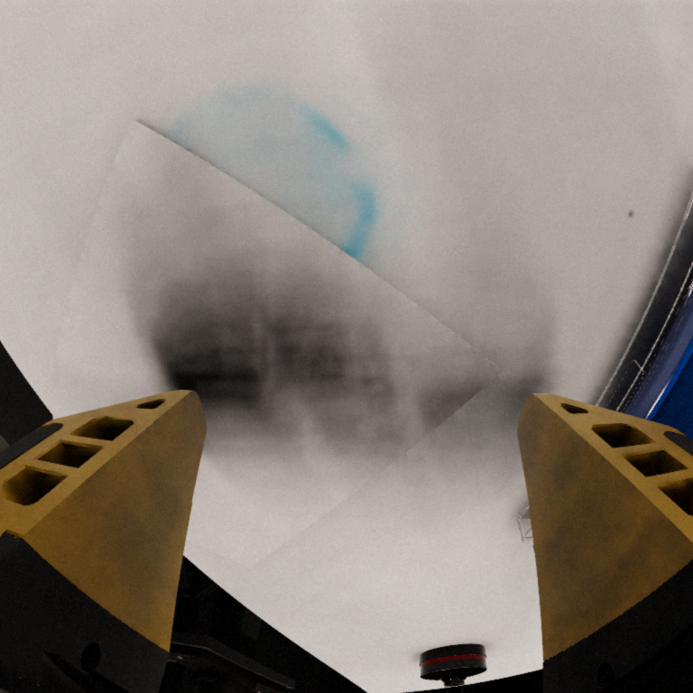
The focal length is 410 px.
(1) Gripper aimed at the spot at (189, 75), within 1.3 inches? Write 1 for yes and 0 for no.
Solution: 0
(2) Gripper aimed at the spot at (466, 559), within 1.9 inches? Write 1 for yes and 0 for no.
Solution: 0
(3) Gripper aimed at the spot at (387, 32), within 2 inches? Write 1 for yes and 0 for no.
Solution: 0
